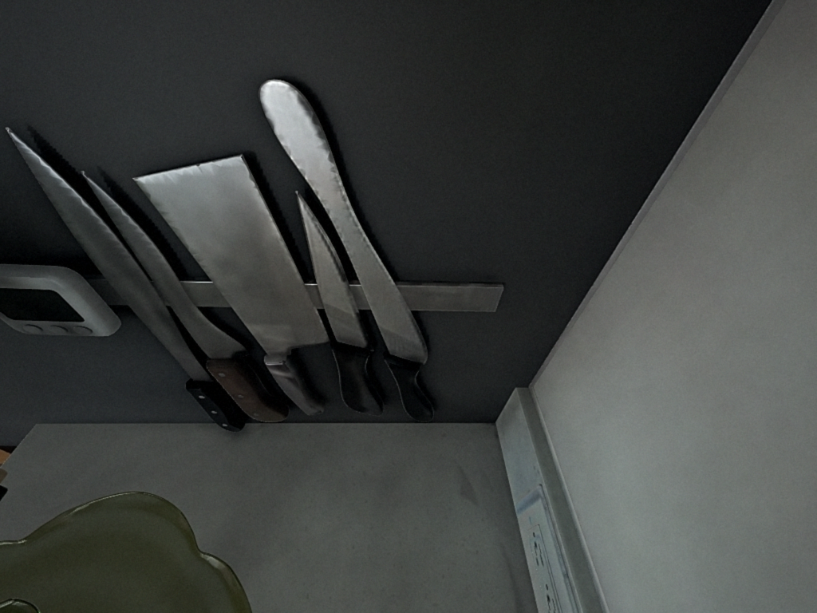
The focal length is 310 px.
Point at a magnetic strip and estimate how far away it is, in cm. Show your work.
Location: (483, 298)
Edge pixels: (402, 295), (500, 297)
Size in the image = √((500 - 402)² + (297 - 295)²) = 98 px
Real size ≈ 8.2 cm
Distance = focal length × real size / size in the image = 310 × 8.2 / 98 = 25.9 cm
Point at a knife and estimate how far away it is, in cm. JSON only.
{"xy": [329, 281], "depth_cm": 23.8}
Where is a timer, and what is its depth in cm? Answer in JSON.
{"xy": [57, 290], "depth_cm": 21.6}
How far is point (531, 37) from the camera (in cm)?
14.5
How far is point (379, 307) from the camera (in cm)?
26.1
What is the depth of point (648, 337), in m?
0.21
